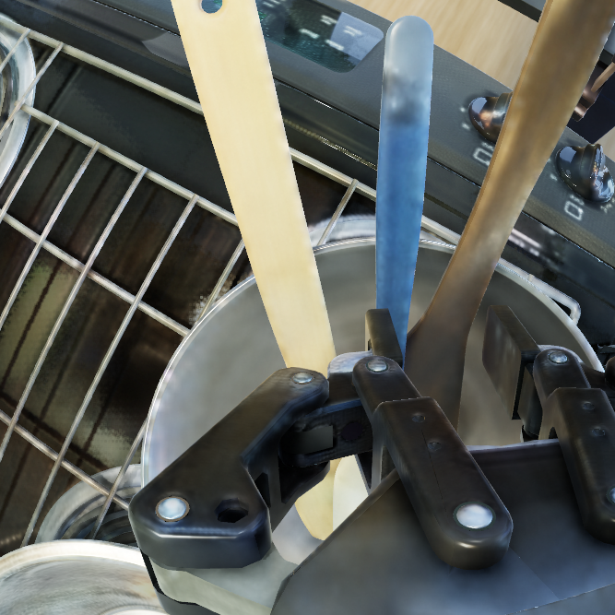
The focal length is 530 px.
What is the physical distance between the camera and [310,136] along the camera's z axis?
1.146 feet

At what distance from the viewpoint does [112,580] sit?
0.297 m

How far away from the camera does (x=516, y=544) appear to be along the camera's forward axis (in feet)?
0.235

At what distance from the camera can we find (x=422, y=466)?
8.3 centimetres

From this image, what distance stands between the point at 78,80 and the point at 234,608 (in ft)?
1.319

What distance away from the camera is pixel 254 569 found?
0.078 meters

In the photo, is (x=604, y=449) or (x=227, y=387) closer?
(x=604, y=449)

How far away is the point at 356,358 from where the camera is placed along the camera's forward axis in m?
0.139

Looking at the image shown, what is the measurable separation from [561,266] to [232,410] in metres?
0.299

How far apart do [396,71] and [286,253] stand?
7.6 centimetres

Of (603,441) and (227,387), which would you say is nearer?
(603,441)

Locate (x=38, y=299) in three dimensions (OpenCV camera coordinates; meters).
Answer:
(-0.196, -0.004, 0.351)

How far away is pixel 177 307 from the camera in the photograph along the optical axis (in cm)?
34.5

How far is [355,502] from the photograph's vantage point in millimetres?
252

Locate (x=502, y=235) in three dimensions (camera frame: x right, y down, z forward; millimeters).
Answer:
(70, -26, 180)

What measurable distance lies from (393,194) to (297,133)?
0.190 m

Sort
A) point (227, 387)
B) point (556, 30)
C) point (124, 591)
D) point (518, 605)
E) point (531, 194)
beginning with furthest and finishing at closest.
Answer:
1. point (531, 194)
2. point (124, 591)
3. point (227, 387)
4. point (556, 30)
5. point (518, 605)
